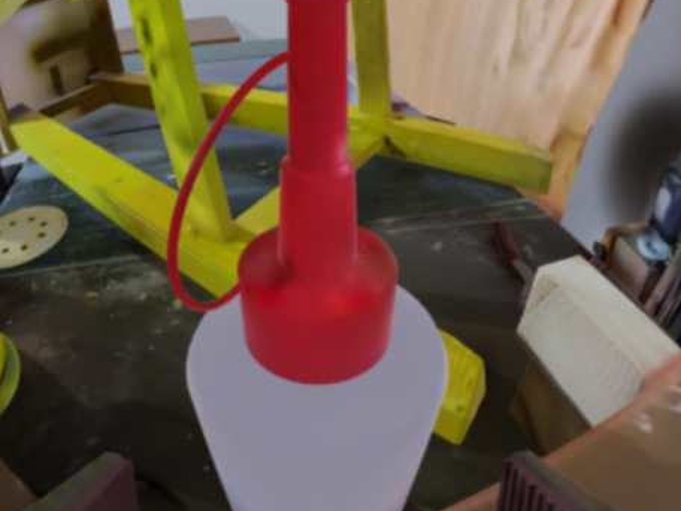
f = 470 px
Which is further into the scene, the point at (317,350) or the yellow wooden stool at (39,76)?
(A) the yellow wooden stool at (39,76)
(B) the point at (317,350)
A

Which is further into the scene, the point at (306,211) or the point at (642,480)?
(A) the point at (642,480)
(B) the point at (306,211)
A

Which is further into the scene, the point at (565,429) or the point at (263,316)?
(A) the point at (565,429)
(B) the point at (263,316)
A

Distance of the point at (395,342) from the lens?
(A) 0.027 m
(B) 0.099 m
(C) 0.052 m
B

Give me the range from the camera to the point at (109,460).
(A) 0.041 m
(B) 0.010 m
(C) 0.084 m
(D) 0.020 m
C

